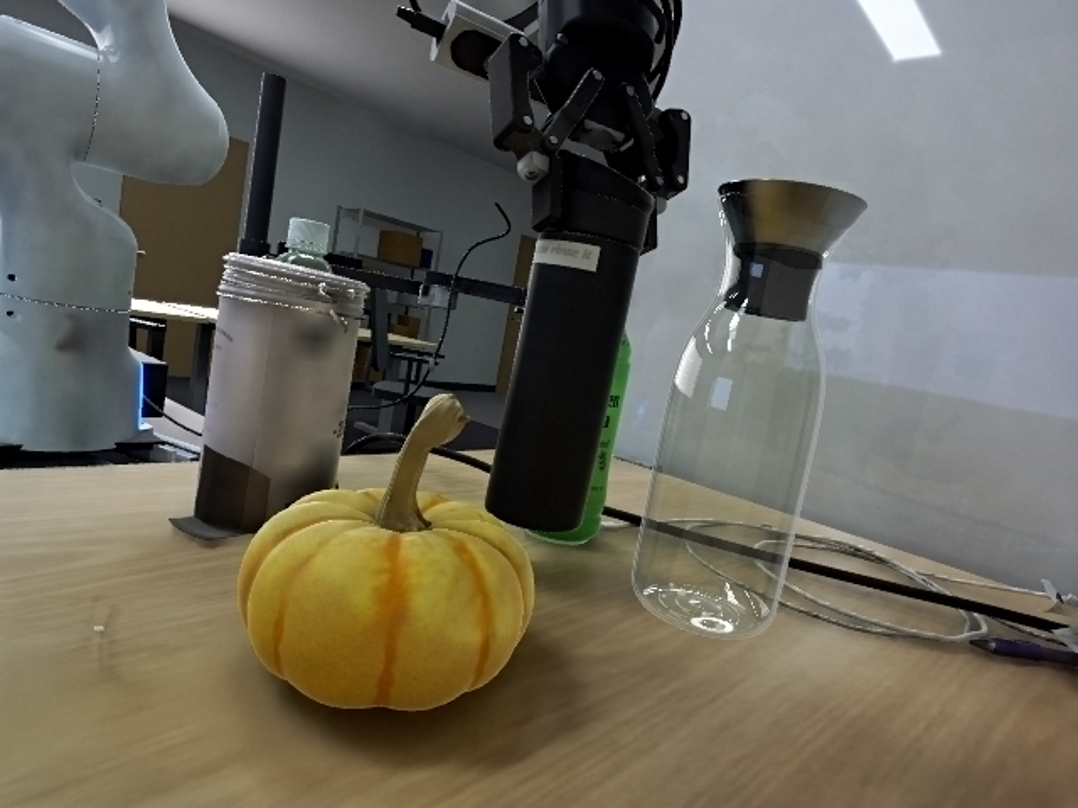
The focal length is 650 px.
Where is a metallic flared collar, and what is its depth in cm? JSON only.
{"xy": [811, 199], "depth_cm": 33.7}
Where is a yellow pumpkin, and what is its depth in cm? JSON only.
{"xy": [361, 571], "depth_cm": 23.3}
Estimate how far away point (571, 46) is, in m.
0.391
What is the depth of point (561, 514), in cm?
39.1
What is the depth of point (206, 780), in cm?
20.6
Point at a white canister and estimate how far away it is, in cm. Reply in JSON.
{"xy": [275, 339], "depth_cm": 39.2}
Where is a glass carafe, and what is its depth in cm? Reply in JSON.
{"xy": [715, 398], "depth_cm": 35.5}
